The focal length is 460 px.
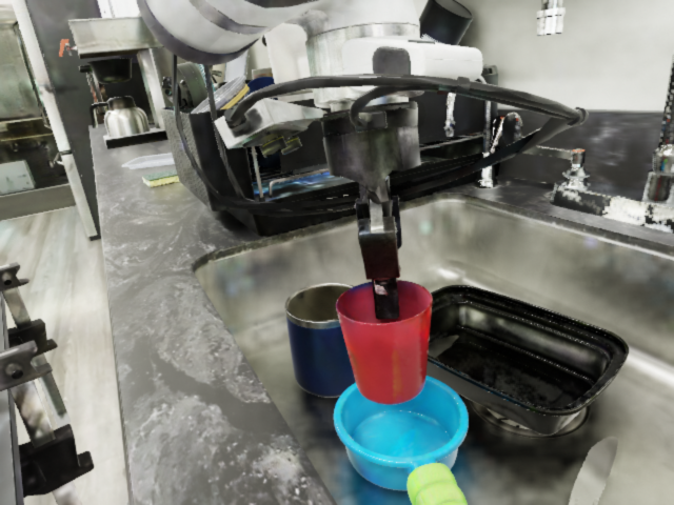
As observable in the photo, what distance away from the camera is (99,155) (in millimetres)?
1581

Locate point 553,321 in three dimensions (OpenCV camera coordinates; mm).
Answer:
(243, 77, 511)

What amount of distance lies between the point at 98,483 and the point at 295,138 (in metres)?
1.404

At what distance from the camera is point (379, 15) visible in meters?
0.311

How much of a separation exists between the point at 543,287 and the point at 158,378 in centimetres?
47.0

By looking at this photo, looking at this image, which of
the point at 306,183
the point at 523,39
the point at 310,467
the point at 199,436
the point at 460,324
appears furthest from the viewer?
the point at 306,183

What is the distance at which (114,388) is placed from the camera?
178.1cm

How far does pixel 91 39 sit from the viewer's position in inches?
63.96

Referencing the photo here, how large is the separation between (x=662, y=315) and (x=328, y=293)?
0.347 m

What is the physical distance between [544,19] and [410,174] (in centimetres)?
27.5

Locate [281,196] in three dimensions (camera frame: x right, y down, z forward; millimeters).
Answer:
(-86, -88, 711)

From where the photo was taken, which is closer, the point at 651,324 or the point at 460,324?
the point at 651,324

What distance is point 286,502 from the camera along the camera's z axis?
21.5 cm

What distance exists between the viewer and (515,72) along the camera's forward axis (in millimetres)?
688

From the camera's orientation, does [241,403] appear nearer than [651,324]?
Yes

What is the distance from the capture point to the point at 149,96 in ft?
6.147

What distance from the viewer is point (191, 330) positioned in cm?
37.6
